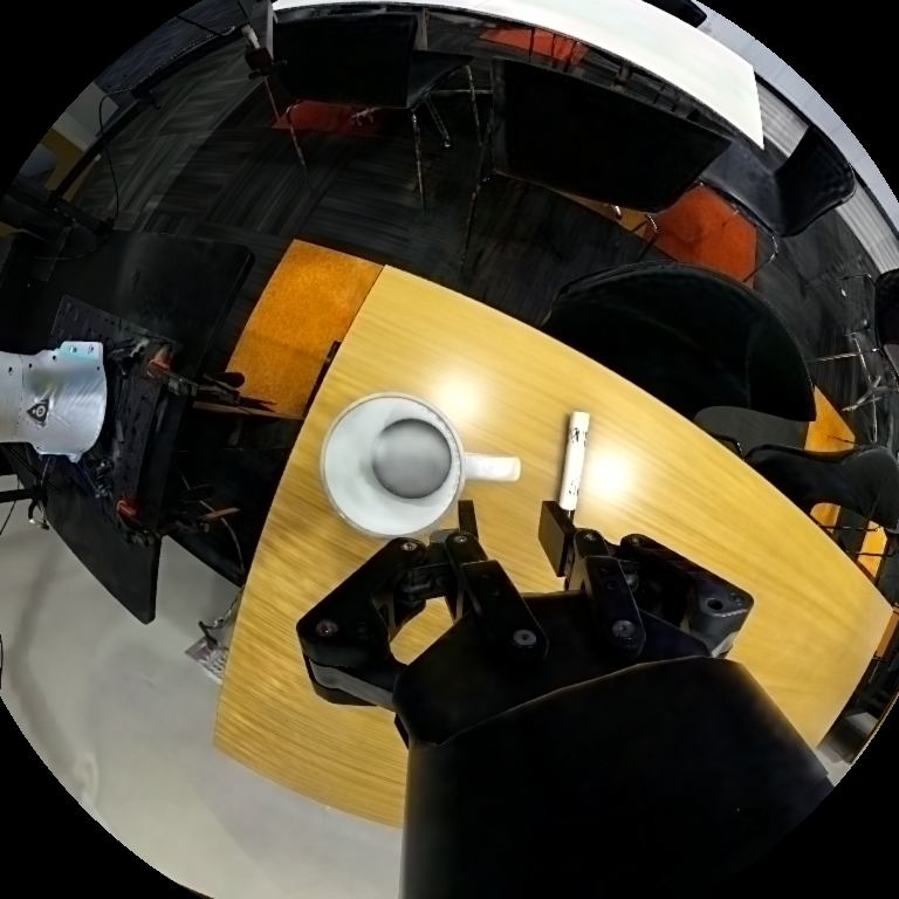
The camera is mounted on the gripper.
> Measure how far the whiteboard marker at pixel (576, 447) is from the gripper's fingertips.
16.9 cm
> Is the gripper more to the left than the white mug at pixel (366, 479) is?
no
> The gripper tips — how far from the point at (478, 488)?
15.8 cm
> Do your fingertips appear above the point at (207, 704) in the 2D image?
yes
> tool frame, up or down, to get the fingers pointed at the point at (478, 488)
down
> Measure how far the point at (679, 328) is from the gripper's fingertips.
43.7 cm
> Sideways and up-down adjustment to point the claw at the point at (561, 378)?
right: 8.2 cm / up: 6.0 cm
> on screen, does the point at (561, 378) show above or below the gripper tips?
above
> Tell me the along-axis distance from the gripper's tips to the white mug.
12.0 cm
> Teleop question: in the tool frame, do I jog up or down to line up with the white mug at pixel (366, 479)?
down
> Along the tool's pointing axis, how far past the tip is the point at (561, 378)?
17.6 cm
